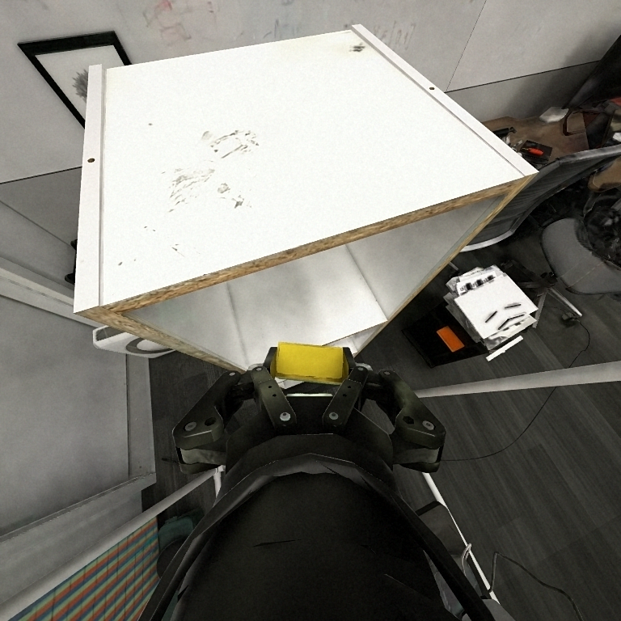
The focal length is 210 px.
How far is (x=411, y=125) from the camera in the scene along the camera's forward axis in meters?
0.180

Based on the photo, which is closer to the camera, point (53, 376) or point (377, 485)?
point (377, 485)

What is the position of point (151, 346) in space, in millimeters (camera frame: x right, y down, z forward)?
(-927, 210, 1240)

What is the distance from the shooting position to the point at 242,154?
166 millimetres

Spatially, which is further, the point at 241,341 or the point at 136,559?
the point at 136,559

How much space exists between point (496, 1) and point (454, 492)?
2.345 m

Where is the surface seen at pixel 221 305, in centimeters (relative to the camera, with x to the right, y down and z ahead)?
(-15.1, -0.9, 35.8)

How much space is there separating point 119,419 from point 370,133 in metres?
1.805

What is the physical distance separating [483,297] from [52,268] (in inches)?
80.43

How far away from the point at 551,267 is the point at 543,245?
152 mm

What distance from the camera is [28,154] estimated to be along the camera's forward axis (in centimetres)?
81.6

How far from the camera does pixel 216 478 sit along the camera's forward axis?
46.90 inches

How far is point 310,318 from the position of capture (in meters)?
0.431

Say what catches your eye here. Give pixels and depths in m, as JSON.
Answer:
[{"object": "white shelf cabinet", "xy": [225, 168], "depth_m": 0.159}, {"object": "chair", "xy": [589, 271], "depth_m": 1.203}, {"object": "yellow block", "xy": [319, 356], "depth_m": 0.193}]

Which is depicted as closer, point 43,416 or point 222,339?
point 222,339

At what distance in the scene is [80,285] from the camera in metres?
0.118

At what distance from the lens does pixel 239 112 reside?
18.9 centimetres

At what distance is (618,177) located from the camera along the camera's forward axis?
3.525ft
